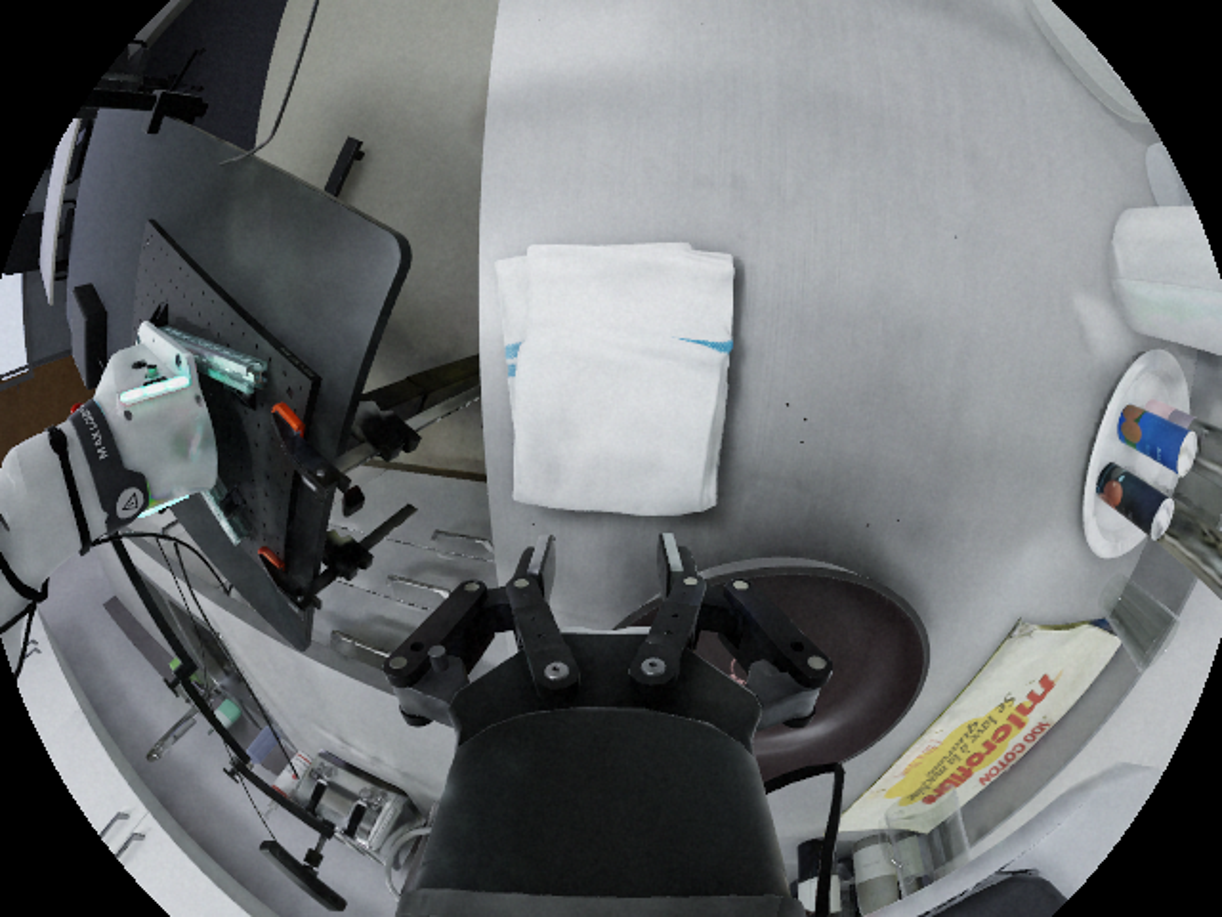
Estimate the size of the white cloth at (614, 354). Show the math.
Actual span ≈ 18.3 cm
Endpoints: (614, 244), (614, 511)
Span in pixels = 511 - 244 = 267 px
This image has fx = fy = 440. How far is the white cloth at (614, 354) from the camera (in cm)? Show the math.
Depth = focal length * actual span / span in pixels = 440 * 18.3 / 267 = 30.2 cm
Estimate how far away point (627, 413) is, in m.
0.287
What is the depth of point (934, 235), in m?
0.224
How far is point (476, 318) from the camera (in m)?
1.259
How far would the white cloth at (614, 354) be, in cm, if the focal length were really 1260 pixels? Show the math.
Depth = focal length * actual span / span in pixels = 1260 * 18.3 / 267 = 86.4 cm
